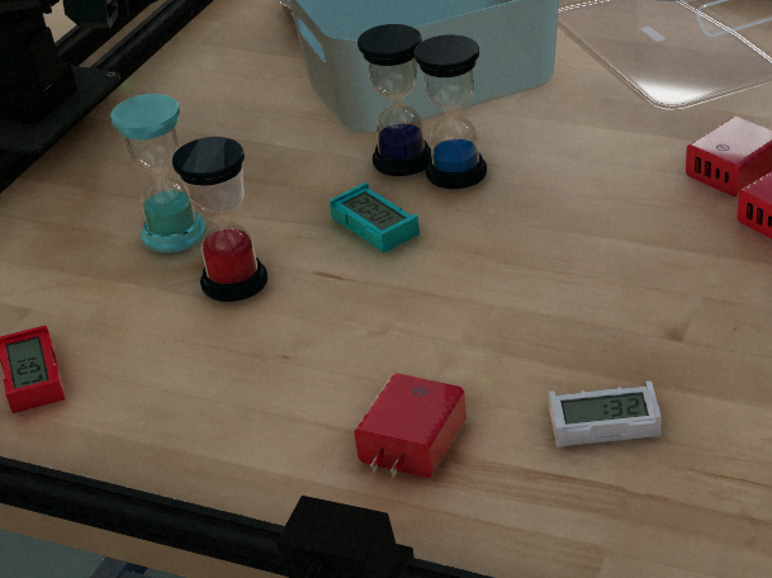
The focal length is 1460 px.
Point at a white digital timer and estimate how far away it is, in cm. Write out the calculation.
Position in the image: (572, 415)
Endpoints: (551, 420), (659, 408)
Apparent size = √((659 - 551)² + (420 - 408)²) = 109 px
Physical size ≈ 6.4 cm
Distance from the camera = focal length × physical size / apparent size = 1460 × 6.4 / 109 = 85.7 cm
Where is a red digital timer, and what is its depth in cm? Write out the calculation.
Position in the image: (32, 358)
Endpoints: (3, 375), (57, 362)
Apparent size = √((57 - 3)² + (375 - 362)²) = 56 px
Physical size ≈ 3.5 cm
Distance from the camera = focal length × physical size / apparent size = 1460 × 3.5 / 56 = 91.2 cm
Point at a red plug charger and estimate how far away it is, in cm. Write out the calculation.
Position in the image: (415, 411)
Endpoints: (384, 467), (435, 381)
Apparent size = √((435 - 384)² + (467 - 381)²) = 100 px
Physical size ≈ 6.1 cm
Distance from the camera = focal length × physical size / apparent size = 1460 × 6.1 / 100 = 89.1 cm
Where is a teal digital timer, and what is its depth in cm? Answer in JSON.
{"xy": [353, 205], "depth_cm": 104.4}
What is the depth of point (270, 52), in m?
1.26
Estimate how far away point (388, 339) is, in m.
0.95
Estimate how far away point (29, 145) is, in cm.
111.4
